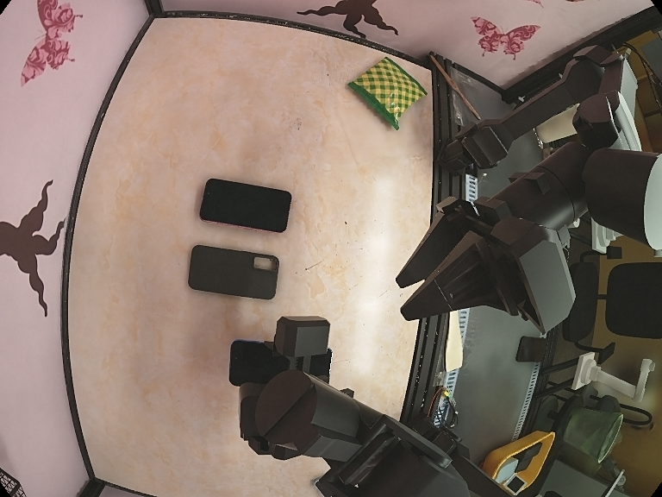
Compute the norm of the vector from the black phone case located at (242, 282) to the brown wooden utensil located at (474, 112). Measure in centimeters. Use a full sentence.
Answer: The black phone case located at (242, 282) and the brown wooden utensil located at (474, 112) sit about 67.3cm from each other.
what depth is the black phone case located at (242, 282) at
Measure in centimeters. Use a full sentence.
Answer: The camera's distance to the black phone case located at (242, 282) comes out to 43.9cm.
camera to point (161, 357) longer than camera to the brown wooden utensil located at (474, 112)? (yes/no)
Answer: no
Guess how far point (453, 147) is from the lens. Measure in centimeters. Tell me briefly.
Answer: Measured from the camera, point (453, 147) is 50.8cm away.
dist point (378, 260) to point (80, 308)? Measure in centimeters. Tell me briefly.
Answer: Measured in 3D, the distance from point (378, 260) to point (80, 308) is 58.3cm.
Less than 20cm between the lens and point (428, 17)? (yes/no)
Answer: no
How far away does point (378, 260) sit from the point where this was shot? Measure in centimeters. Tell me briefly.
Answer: The scene depth at point (378, 260) is 51.3cm.
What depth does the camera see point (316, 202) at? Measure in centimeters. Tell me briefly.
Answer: The range from the camera to point (316, 202) is 48.8cm.
